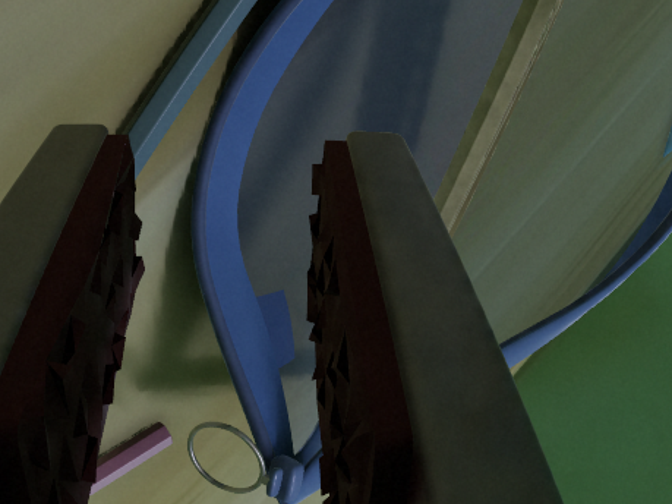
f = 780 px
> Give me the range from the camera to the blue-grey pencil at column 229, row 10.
15.6 centimetres
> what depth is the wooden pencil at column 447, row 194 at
20.8 centimetres
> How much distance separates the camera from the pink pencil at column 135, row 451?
22.0 centimetres
